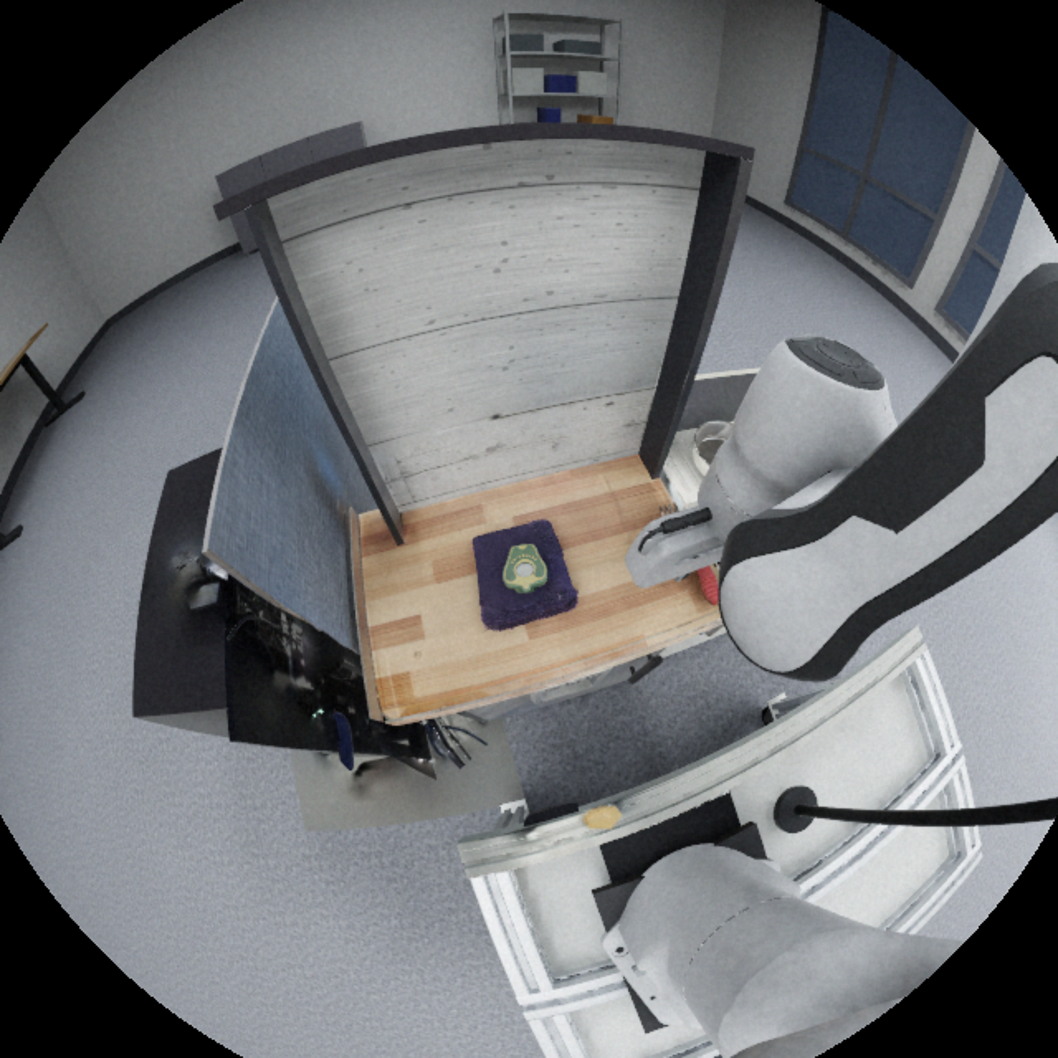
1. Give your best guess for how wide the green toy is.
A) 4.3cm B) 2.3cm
A
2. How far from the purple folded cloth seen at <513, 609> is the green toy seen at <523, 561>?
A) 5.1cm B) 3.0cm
A
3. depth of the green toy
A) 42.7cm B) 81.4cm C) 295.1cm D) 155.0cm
A
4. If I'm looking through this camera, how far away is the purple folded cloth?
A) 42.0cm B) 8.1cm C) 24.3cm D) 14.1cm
A
